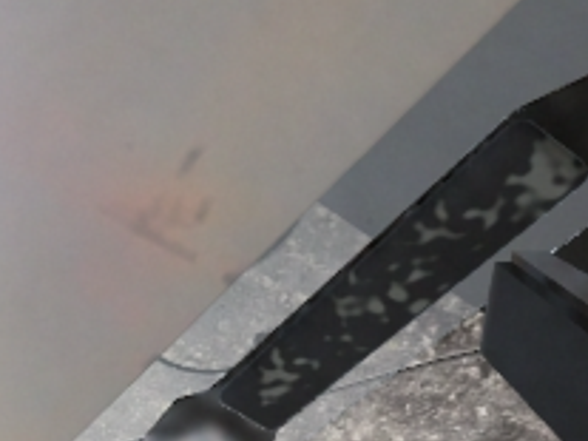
Which is the more distant of pixel (546, 95) and pixel (552, 405)?
(1) pixel (546, 95)
(2) pixel (552, 405)

(1)

If you measured straight from pixel (526, 135) to the dark pointed knife at (526, 177) with a ruler, what would you get?

0.8 centimeters.

How far off is the dark pointed knife at (526, 177) from whoever took this picture?
(1) 21.1 centimeters
(2) 12.6 centimeters
(3) 35.4 centimeters

(2)

In this image, which is closer: pixel (526, 135) or pixel (254, 351)?
(1) pixel (254, 351)
(2) pixel (526, 135)

(2)

What's the spatial distance between pixel (518, 112) and pixel (552, 405)?
(1) 1.5 centimeters
(2) 6.0 centimeters
(3) 3.0 centimeters

(2)

